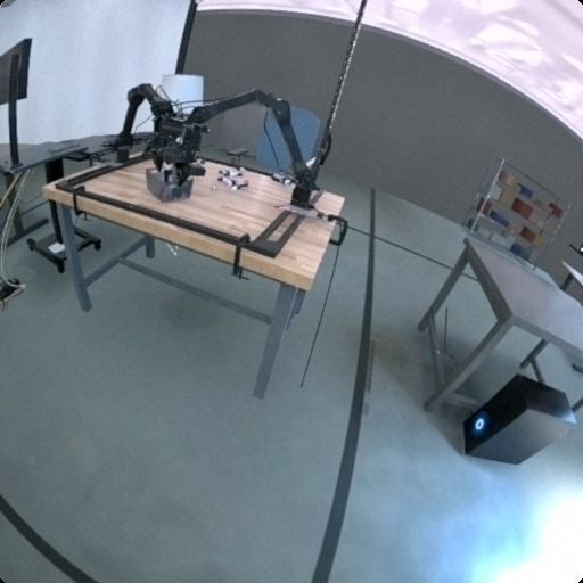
What's the 3D distance point [254, 203] to point [109, 164]?
A: 144.1 centimetres
B: 42.9 centimetres
C: 264.2 centimetres
D: 78.6 centimetres
D
What's the distance to point [254, 203] from the camera position?
A: 25.8 centimetres
B: 51.3 centimetres
C: 12.9 centimetres
D: 102.1 centimetres
D
Can you tell me whether point [145, 186] or point [235, 271] is closer to the camera?
A: point [235, 271]
B: point [145, 186]
A
i need the depth for point [238, 257]
A: 70.7 centimetres
B: 40.9 centimetres
A
Point [109, 164] and point [475, 249]: how much farther off is the second one?
A: 16.6 centimetres
B: 39.8 centimetres
C: 61.7 centimetres
D: 25.7 centimetres
D
Say the depth of point [210, 172].
A: 61.1 centimetres
B: 123.5 centimetres
B
